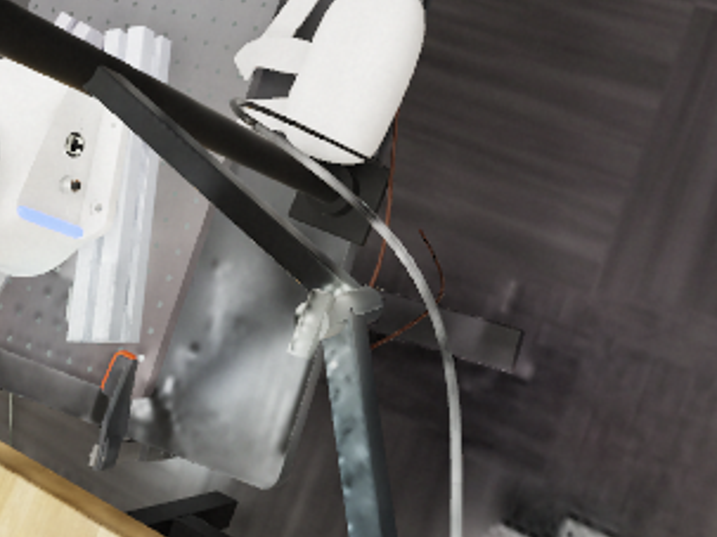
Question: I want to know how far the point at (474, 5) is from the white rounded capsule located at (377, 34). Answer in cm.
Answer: 94.0cm

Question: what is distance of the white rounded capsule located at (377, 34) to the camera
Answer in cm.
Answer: 76.0cm

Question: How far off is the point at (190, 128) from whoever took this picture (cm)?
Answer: 61.7cm

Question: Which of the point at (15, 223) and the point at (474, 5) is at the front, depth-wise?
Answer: The point at (15, 223)

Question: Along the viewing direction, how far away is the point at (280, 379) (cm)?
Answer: 84.1cm

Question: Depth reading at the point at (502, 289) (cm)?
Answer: 155.0cm

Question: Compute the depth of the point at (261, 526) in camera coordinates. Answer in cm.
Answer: 169.9cm

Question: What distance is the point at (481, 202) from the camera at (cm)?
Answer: 158.3cm

